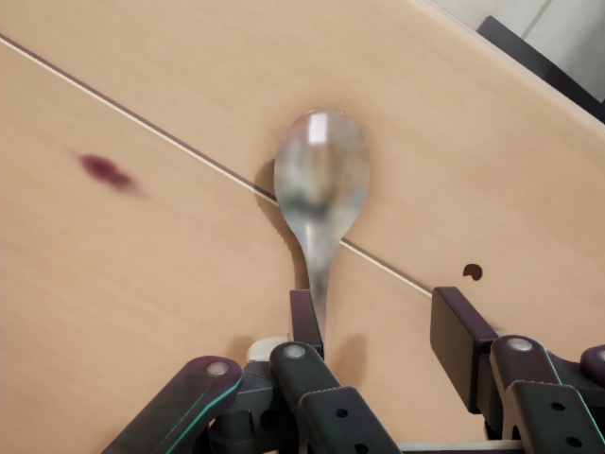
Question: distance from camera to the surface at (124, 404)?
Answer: Approx. 216 millimeters

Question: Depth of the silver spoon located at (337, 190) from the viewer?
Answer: Approx. 190 millimeters

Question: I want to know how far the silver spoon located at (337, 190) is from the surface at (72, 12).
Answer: Approx. 109 millimeters

